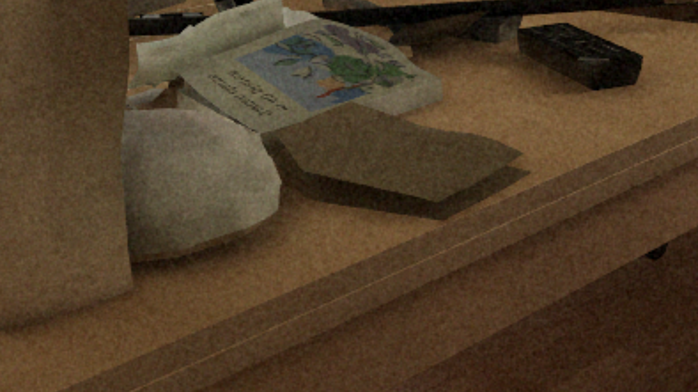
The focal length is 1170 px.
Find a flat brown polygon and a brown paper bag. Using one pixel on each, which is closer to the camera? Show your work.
Flat brown polygon: at (404, 160), depth ≈ 84.2 cm
Brown paper bag: at (29, 146), depth ≈ 68.0 cm
Depths: 68.0 < 84.2
Closer to the camera: brown paper bag
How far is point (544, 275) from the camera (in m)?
0.880
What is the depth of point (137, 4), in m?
1.392
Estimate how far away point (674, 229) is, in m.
0.983
